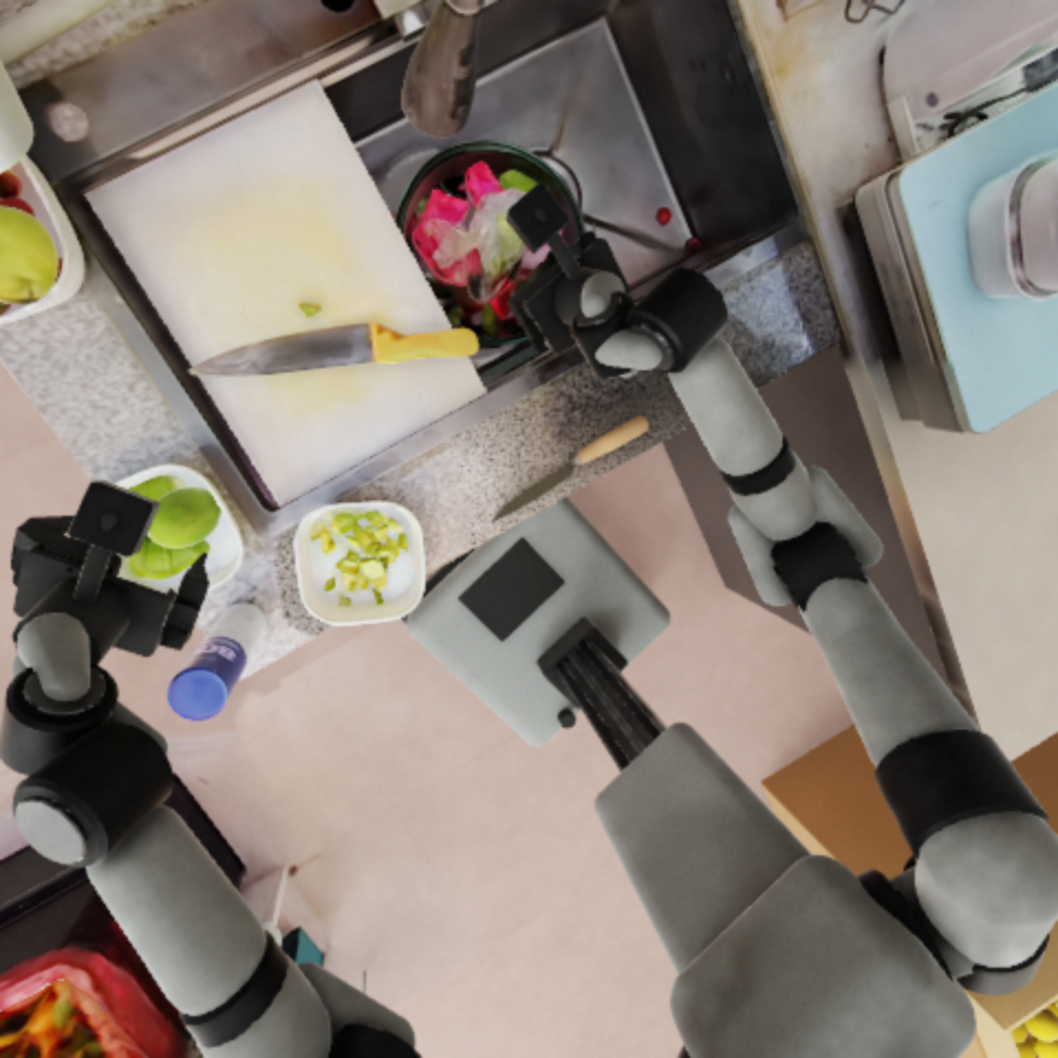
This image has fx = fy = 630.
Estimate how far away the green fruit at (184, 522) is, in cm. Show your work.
True size ~ 6.4 cm
Endpoints: (176, 548), (196, 487)
Size in the image = sqrt((196 - 176)**2 + (548 - 487)**2) = 64 px
Depth = focal length * true size / size in the image = 630 * 6.4 / 64 = 63.0 cm
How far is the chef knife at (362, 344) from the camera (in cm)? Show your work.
True size ~ 28.6 cm
Endpoints: (205, 359), (473, 334)
Size in the image = sqrt((473 - 205)**2 + (359 - 334)**2) = 269 px
Depth = focal length * true size / size in the image = 630 * 28.6 / 269 = 67.0 cm
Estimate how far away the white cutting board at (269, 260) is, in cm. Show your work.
True size ~ 26.7 cm
Endpoints: (161, 319), (383, 199)
Size in the image = sqrt((383 - 161)**2 + (319 - 199)**2) = 252 px
Depth = focal length * true size / size in the image = 630 * 26.7 / 252 = 66.8 cm
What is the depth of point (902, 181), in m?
0.629
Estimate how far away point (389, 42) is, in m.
0.669
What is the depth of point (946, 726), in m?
0.466
